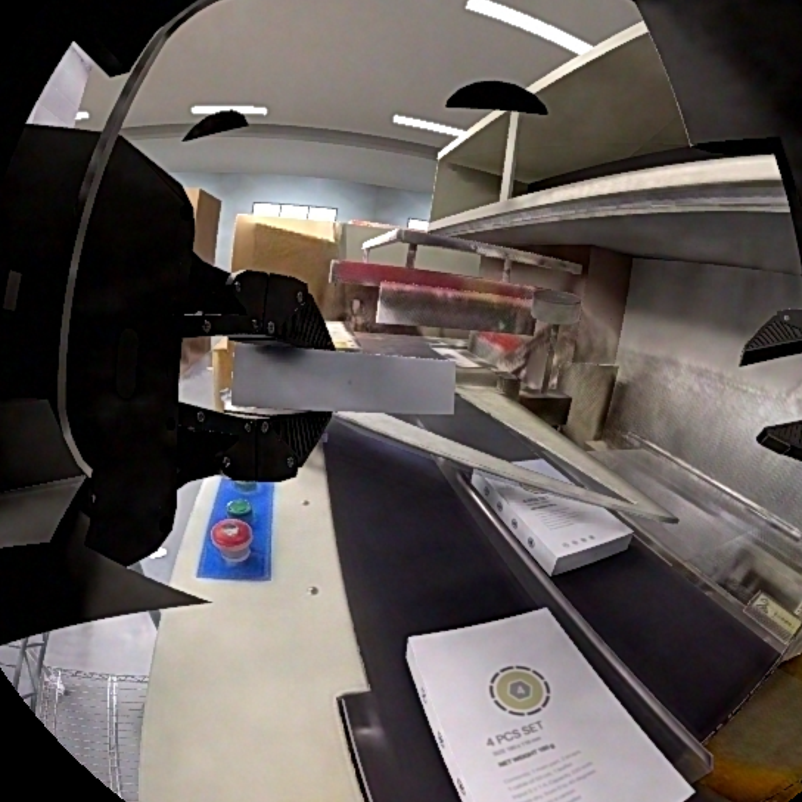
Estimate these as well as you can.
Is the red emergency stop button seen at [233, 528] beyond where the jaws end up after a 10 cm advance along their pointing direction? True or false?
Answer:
false
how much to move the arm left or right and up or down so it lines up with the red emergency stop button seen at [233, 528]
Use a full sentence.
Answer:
Aligning the claw with the red emergency stop button seen at [233, 528] in the tool frame takes 12.3 cm to the left and 13.2 cm down.
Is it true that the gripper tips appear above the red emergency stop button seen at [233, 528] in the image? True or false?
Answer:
True.
